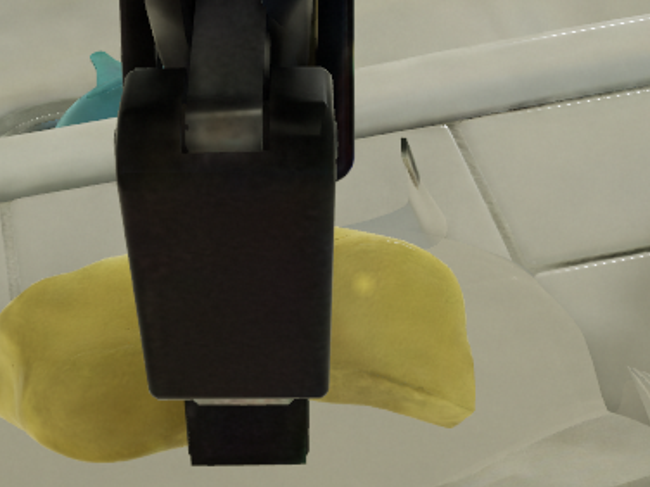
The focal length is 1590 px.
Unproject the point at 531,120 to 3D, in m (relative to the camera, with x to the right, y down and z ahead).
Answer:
(0.051, -0.031, 0.393)

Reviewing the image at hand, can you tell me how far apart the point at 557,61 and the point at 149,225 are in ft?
0.731

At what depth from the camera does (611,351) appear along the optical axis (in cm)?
33.4

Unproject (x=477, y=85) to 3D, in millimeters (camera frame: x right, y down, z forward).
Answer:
(38, -40, 398)

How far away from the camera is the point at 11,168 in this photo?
381 millimetres

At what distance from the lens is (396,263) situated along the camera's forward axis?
308 millimetres

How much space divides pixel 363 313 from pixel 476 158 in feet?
0.300

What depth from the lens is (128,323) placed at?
0.301 meters

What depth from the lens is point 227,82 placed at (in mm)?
201

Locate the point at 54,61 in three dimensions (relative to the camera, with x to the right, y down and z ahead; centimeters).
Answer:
(-13.1, -8.8, 76.1)

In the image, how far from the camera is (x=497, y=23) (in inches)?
30.23

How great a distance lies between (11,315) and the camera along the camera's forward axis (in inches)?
11.92

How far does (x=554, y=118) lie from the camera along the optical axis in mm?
393

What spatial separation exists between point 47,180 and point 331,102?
0.192 meters

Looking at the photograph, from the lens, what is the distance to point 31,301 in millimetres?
306

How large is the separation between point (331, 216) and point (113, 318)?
0.360 feet
